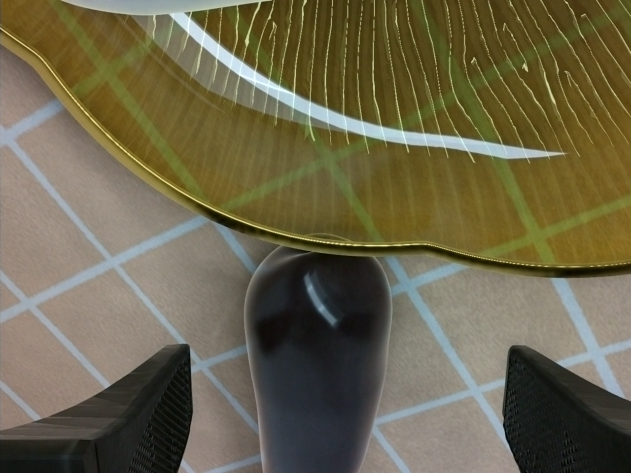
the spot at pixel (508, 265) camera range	14.1 centimetres
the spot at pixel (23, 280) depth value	21.4 centimetres
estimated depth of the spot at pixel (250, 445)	24.4 centimetres
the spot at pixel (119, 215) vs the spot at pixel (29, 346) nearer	The spot at pixel (119, 215)
